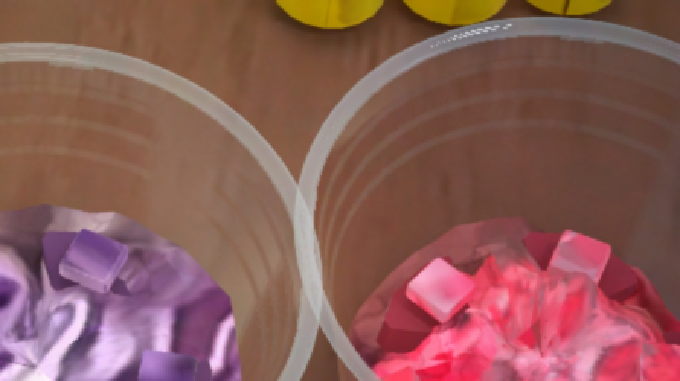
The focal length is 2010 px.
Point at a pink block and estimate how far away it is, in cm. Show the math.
Pixel: (445, 290)
Opposite edges: (422, 271), (460, 309)
Size in the image = sqrt((460 - 422)^2 + (309 - 271)^2) = 54 px
Actual size: about 1.0 cm
Depth = focal length * actual size / size in the image = 2010 * 1.0 / 54 = 37.2 cm
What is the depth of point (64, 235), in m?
0.38
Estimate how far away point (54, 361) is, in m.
0.37
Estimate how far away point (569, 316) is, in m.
0.38
